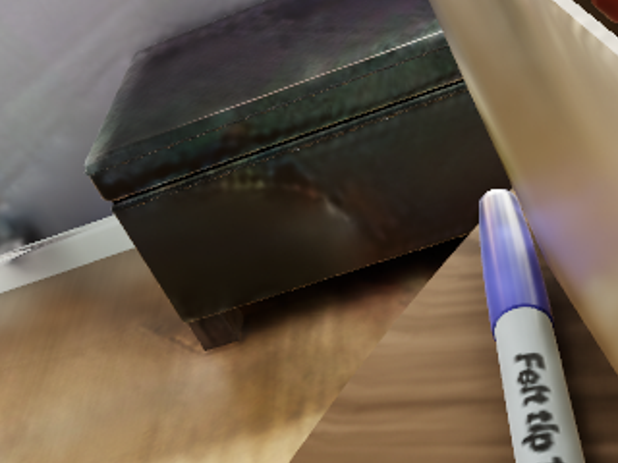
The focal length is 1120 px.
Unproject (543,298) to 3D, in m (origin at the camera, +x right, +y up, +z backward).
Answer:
(0.048, -0.013, -0.229)

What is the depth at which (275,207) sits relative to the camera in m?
1.838

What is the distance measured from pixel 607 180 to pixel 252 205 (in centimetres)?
172.2

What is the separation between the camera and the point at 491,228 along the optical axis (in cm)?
25.1

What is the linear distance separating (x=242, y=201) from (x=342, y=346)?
29.3 cm

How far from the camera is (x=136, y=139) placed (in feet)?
5.901

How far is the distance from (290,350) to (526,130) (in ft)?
5.841

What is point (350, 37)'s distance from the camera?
1.759m

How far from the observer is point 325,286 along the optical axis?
203.7cm

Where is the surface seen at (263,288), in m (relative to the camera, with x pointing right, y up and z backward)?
(-0.077, -0.096, -1.936)

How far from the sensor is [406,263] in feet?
6.518

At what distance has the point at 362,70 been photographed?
1680 millimetres

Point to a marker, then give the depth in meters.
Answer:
[535, 384], 0.205 meters

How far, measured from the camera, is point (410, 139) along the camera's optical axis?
1.747 metres

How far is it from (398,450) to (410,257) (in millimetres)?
1779
